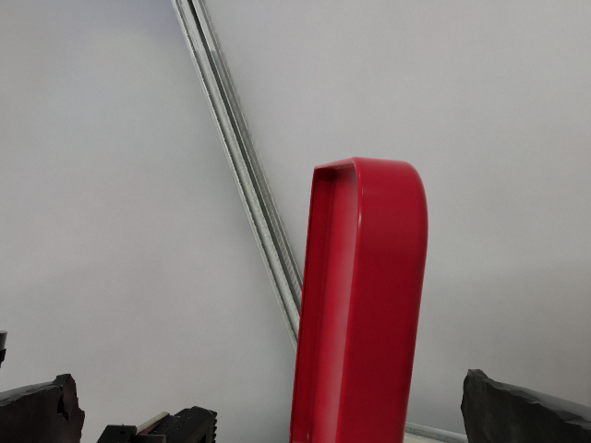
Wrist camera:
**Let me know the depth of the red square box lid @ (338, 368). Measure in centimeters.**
19 centimeters

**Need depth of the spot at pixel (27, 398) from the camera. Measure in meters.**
0.07 meters

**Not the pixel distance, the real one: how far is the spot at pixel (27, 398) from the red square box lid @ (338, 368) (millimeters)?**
144 millimeters

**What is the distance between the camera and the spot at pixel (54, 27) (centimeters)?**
55 centimeters

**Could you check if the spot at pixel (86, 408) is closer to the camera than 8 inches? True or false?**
false

